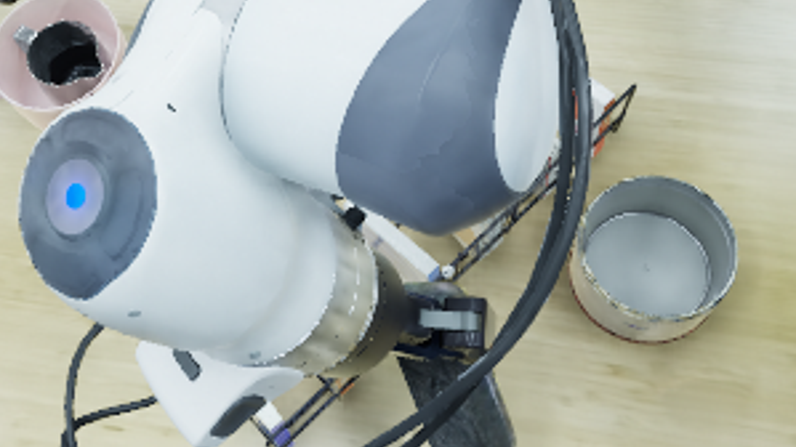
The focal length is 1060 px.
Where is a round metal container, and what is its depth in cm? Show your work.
Pixel: (653, 235)
Edges: (596, 326), (704, 191)
Size in pixels = sqrt((704 - 596)^2 + (326 - 191)^2) = 173 px
True size ≈ 13.6 cm
Distance from the camera = focal length * true size / size in pixels = 1060 * 13.6 / 173 = 83.3 cm
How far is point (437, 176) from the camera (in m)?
0.372
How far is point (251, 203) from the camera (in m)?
0.415
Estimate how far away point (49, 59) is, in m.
1.004
